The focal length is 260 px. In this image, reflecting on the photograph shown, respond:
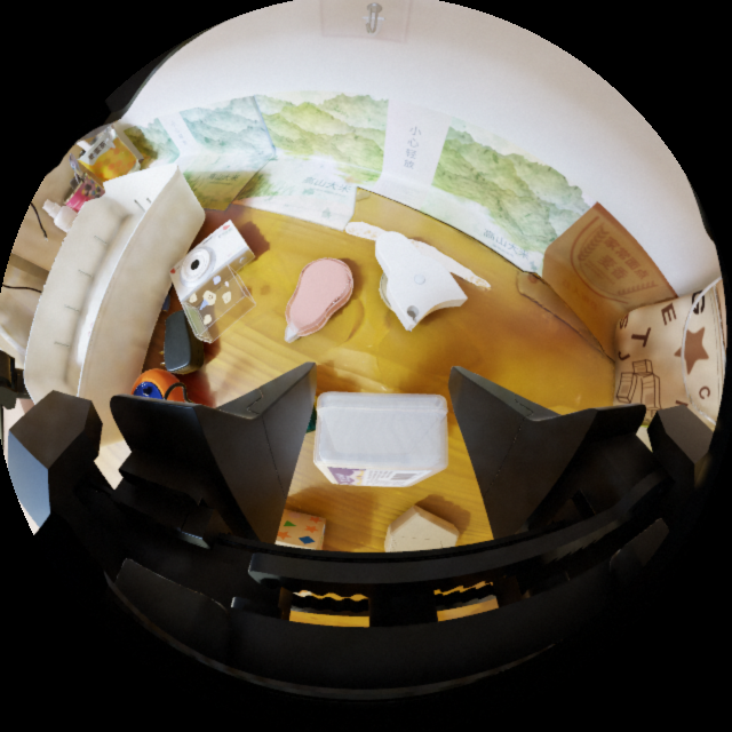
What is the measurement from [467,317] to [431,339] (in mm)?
43

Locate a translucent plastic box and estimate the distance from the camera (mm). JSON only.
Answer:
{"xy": [347, 455], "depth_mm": 99}

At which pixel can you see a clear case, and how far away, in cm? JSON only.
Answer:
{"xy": [212, 297], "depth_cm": 20.0}

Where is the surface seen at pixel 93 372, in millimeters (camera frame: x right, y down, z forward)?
(-255, 6, 142)

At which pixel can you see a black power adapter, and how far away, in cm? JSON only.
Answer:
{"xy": [182, 343], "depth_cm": 19.9}

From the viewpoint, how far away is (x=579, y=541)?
2.5 cm

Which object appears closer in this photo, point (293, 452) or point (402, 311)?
point (293, 452)

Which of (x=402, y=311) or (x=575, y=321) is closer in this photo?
(x=402, y=311)

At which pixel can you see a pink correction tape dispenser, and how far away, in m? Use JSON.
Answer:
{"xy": [309, 296], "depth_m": 0.213}

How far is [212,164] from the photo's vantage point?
25.5 centimetres

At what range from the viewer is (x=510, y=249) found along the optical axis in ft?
0.784

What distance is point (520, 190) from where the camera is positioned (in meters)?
0.186

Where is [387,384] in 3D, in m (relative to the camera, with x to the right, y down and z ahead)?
(0.018, 0.016, 0.222)

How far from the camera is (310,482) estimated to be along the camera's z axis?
8.30 inches

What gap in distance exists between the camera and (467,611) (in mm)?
190

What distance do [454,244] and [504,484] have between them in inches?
9.67

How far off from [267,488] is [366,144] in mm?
318

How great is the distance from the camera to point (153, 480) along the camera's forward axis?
0.114 ft

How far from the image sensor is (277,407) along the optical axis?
2.65 inches

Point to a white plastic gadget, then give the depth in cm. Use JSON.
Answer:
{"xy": [407, 285], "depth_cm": 19.4}

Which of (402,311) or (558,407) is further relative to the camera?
(558,407)

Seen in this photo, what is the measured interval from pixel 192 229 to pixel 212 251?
0.061 metres
